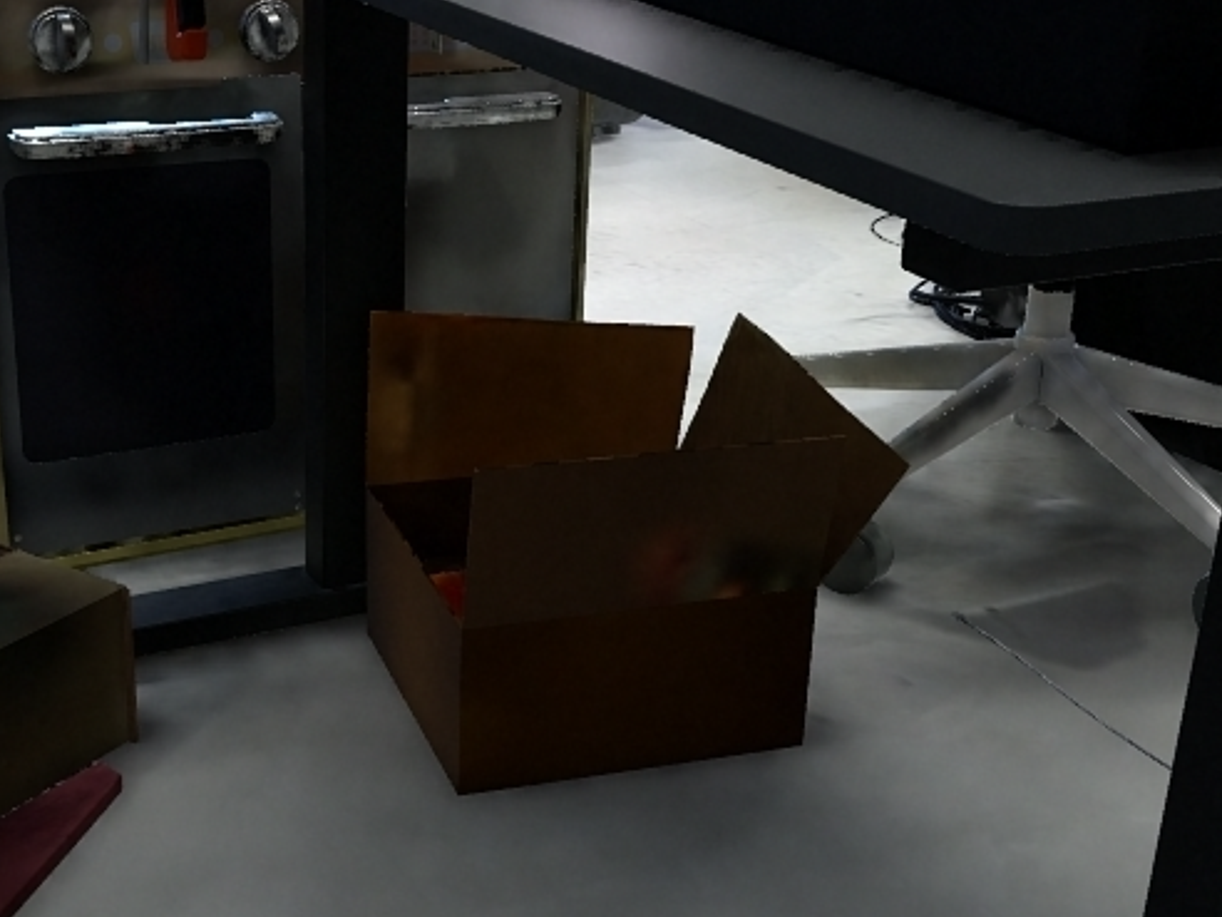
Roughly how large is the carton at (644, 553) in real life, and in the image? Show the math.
True size ≈ 42.4 cm
Opposite edges: (365, 552), (841, 555)
Size in the image = √((841 - 365)² + (555 - 552)²) = 476 px
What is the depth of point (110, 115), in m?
1.793
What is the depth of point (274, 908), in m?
1.449
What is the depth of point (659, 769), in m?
1.655
